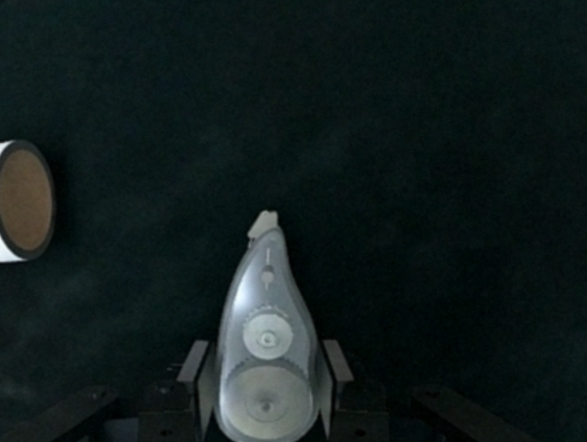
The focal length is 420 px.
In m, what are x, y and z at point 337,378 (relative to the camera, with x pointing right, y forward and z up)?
(0.013, 0.115, -0.046)

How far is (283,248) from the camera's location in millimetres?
138

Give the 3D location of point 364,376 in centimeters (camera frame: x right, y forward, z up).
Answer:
(2.3, 12.5, -4.9)

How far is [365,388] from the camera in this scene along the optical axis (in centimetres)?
10.4

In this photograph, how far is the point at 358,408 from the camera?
96 mm

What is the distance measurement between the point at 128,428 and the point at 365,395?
6.4 centimetres

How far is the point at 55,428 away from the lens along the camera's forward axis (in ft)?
0.254

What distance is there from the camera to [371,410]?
0.312 ft

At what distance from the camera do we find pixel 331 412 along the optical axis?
0.377 ft

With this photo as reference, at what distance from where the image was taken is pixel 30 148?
0.136m

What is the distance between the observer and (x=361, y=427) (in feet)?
0.260

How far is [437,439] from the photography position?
97 millimetres

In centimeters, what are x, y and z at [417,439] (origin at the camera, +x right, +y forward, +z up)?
(3.4, 9.8, -5.8)
